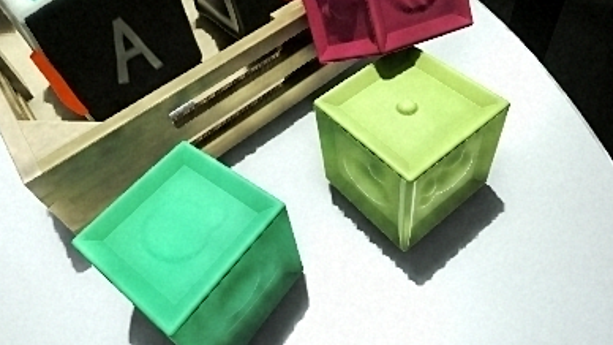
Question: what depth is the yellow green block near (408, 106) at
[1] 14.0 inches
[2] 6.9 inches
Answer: [2]

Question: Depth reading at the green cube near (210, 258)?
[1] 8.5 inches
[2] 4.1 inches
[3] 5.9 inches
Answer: [3]

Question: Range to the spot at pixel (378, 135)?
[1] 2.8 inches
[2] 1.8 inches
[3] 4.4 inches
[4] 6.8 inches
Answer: [4]

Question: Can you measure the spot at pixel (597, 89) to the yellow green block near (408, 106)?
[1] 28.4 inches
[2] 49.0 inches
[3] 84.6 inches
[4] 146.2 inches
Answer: [2]

